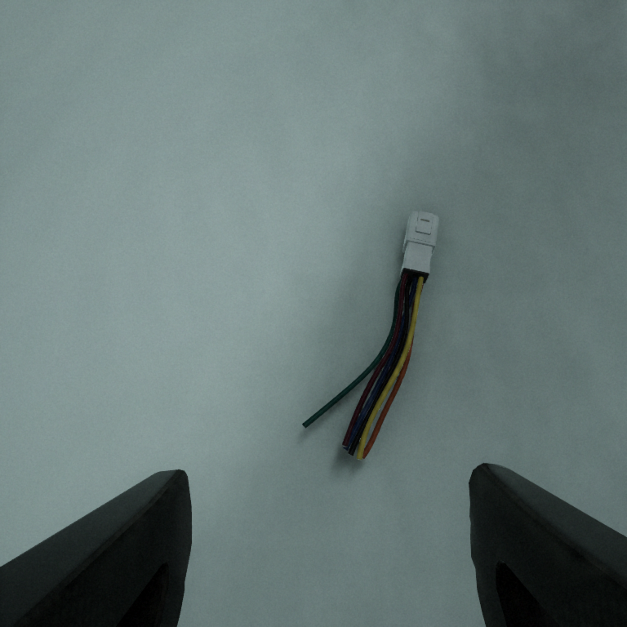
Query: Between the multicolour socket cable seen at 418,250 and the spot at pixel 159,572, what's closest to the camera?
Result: The spot at pixel 159,572.
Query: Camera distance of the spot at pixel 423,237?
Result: Around 17.8 centimetres.
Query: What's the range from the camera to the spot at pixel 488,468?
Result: Around 8.0 centimetres.
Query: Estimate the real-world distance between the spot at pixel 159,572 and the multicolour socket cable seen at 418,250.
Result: Around 13.4 centimetres.
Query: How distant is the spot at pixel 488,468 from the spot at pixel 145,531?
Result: Around 5.2 centimetres.
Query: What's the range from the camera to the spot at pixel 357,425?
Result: Around 14.5 centimetres.
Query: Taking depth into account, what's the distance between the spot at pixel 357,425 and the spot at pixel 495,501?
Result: Around 7.5 centimetres.
